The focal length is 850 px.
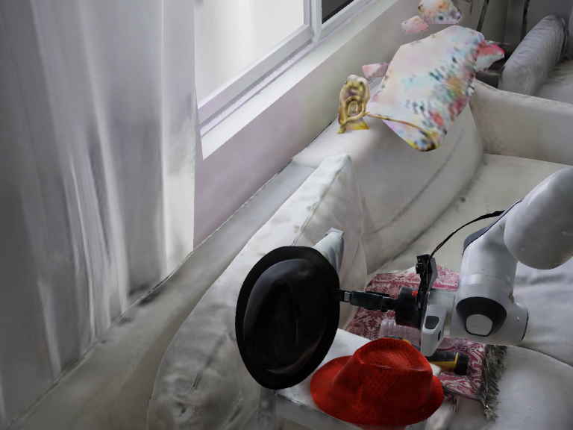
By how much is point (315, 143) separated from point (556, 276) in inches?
30.65

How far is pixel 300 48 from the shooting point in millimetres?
2634

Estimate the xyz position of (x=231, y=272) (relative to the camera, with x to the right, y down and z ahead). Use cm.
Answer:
(-12.2, 12.7, 189.5)

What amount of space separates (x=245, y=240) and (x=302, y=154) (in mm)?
421

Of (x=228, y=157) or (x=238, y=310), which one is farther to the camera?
(x=228, y=157)

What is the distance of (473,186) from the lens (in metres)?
2.817

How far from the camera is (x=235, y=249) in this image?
204.6cm

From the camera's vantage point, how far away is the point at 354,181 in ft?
7.294

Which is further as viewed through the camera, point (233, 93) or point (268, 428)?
point (233, 93)

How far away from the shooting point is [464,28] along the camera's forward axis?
2.797 m

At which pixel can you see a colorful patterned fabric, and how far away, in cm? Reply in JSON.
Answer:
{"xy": [418, 83], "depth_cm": 250.8}

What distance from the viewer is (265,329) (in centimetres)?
156.7

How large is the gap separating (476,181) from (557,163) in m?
0.302

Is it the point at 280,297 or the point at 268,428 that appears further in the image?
the point at 268,428

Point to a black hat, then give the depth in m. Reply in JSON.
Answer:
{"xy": [270, 342], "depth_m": 1.565}

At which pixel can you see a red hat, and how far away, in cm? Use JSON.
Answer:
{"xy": [357, 392], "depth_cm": 159.0}

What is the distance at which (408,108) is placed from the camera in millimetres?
2411

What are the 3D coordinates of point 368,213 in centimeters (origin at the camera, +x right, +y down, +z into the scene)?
(23.2, -0.3, 239.5)

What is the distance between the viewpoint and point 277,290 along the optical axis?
1541 mm

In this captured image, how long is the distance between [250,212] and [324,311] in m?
0.646
